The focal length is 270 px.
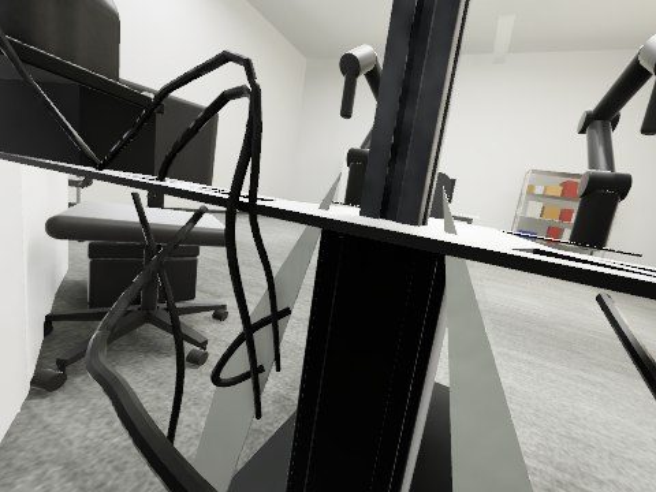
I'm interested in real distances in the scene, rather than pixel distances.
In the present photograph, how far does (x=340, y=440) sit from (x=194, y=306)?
1.266 meters

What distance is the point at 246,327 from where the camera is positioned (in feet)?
0.531

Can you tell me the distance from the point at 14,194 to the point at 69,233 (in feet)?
0.482

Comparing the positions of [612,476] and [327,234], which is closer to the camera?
[327,234]

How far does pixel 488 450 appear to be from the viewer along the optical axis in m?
0.133

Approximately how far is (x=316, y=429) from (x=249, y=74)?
0.713ft

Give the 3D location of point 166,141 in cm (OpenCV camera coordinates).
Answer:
(-66.5, -45.2, 129.2)

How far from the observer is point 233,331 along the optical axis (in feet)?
4.291

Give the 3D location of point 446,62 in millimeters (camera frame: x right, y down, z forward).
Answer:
(67, -101, 137)

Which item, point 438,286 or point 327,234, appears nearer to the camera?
point 438,286

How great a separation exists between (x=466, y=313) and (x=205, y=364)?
1.126 metres

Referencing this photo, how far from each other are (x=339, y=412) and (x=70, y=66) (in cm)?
32.2

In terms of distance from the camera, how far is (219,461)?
0.246 meters

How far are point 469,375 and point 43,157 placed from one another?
373 mm

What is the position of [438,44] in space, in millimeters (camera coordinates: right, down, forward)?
(63, -112, 139)

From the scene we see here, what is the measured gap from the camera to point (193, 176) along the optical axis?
1.367 meters

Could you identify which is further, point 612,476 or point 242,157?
point 612,476

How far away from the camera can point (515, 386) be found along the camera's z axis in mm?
1029

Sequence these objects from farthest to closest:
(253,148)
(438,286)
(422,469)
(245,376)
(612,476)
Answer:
(612,476)
(422,469)
(245,376)
(438,286)
(253,148)

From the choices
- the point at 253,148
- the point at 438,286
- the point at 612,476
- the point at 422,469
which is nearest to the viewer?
the point at 253,148

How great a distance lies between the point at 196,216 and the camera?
0.198 meters

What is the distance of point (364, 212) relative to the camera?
17.0 cm

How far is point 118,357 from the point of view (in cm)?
107.6
